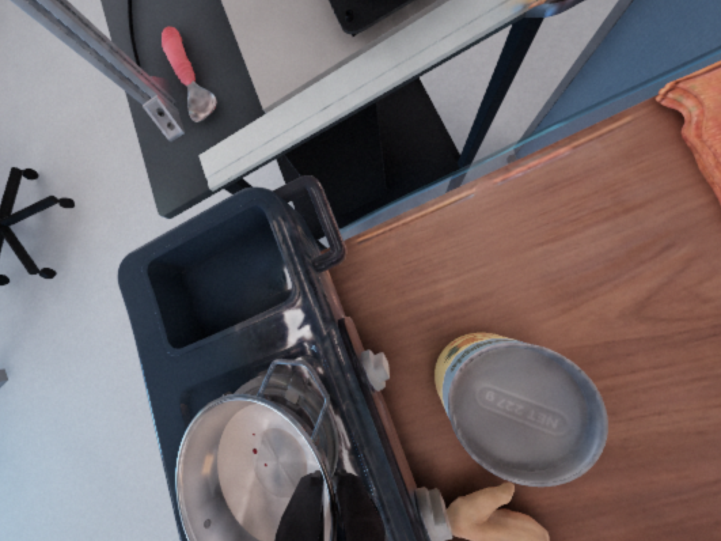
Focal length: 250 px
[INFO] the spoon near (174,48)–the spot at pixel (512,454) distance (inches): 17.1
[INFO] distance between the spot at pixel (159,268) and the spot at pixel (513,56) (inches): 21.0
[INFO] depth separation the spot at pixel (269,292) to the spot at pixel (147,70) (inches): 3.2
